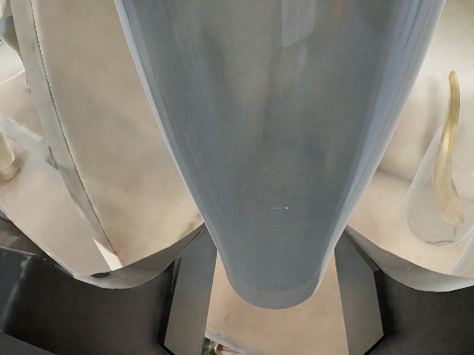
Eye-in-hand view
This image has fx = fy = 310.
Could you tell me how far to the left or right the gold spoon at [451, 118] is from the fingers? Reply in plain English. Close to 12.1 centimetres to the right.
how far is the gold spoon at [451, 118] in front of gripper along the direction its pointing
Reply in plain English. Looks like 7.7 centimetres.
